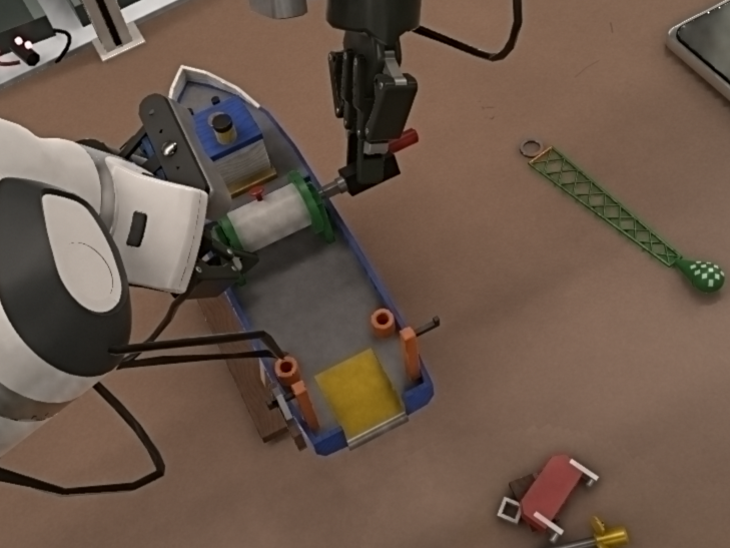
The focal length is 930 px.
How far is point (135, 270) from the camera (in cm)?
55.2
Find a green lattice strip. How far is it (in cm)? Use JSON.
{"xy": [701, 278], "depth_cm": 90.6}
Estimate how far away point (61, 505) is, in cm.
90.8
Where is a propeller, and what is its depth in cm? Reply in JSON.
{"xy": [609, 541], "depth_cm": 78.2}
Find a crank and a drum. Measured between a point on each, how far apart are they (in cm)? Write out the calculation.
Crank: pixel (348, 174), depth ≈ 77.2 cm
Drum: pixel (281, 219), depth ≈ 75.8 cm
Gap across the image ≈ 6.7 cm
Depth gap = 77.2 - 75.8 = 1.4 cm
Distance = √(gap across the image² + depth gap²) = √(6.7² + 1.4²) = 6.8 cm
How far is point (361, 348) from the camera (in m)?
0.734
